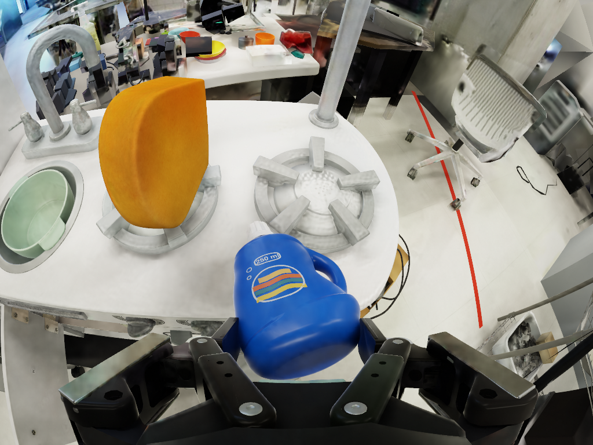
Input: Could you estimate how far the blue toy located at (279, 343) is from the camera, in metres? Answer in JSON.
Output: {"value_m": 0.123}
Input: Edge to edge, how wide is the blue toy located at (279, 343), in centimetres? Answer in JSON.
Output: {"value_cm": 7.1}
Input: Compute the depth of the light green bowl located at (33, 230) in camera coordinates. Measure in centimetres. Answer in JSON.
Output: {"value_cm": 25.2}
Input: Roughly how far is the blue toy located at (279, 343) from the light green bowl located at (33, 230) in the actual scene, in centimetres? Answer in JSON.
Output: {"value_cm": 37.5}
